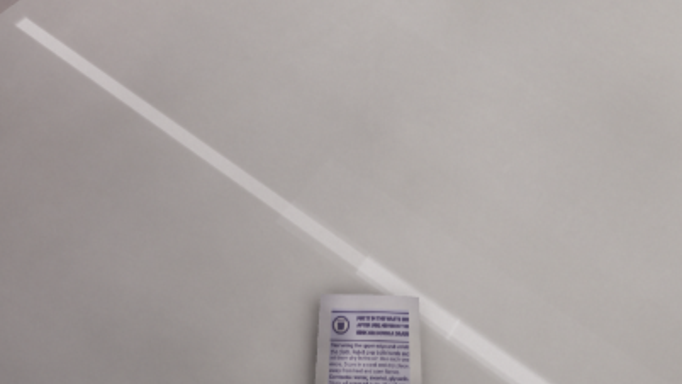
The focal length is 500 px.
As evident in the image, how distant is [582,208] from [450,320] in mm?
88

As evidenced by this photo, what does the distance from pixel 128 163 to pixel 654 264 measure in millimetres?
260

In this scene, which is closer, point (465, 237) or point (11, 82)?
point (465, 237)

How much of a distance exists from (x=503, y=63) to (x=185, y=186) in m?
0.181

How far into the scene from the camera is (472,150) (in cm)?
25.4

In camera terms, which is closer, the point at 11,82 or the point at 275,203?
the point at 275,203

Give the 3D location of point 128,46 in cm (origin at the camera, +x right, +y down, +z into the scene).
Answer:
(-11.4, -8.0, 28.7)

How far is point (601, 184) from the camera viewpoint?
0.243 meters

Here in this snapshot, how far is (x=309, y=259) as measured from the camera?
0.775ft

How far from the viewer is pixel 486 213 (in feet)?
0.788

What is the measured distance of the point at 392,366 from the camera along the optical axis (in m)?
0.210

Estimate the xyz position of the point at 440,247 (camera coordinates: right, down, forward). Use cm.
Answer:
(4.8, 2.6, 23.5)

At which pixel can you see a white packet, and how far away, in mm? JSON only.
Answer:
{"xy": [368, 361], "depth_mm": 209}

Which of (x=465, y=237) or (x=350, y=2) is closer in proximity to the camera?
(x=465, y=237)

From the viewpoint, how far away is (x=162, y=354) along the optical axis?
0.224 meters

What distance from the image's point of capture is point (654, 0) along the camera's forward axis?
0.941 ft

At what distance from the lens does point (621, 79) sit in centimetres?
26.6

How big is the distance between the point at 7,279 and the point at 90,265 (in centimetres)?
3.5
